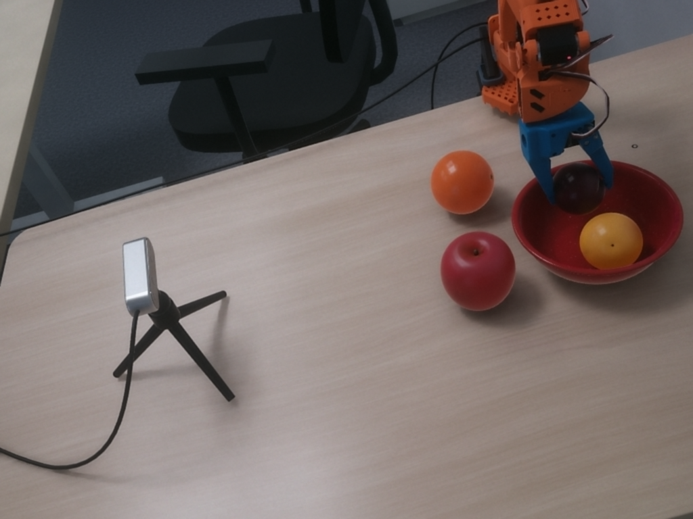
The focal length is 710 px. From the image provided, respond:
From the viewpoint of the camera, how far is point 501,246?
0.691 meters

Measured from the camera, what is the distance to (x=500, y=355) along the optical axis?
0.690 meters

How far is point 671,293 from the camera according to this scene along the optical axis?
27.39 inches

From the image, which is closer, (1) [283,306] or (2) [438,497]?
(2) [438,497]

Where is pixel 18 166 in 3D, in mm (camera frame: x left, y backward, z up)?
(525, -1131, 149)

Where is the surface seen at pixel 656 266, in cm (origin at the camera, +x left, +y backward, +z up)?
(-31.6, -72.1, -0.7)

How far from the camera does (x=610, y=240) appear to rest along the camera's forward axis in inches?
27.01

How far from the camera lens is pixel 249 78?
5.383ft

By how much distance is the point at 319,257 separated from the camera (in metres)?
0.833

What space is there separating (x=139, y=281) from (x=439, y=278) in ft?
1.039

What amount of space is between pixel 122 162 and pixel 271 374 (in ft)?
6.019

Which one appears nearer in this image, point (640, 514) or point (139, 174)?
point (640, 514)

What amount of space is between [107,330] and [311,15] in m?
1.201

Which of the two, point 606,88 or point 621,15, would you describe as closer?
point 606,88

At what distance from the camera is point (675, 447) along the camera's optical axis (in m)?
0.593

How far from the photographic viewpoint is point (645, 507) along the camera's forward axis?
0.566m

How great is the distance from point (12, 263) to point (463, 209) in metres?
0.603
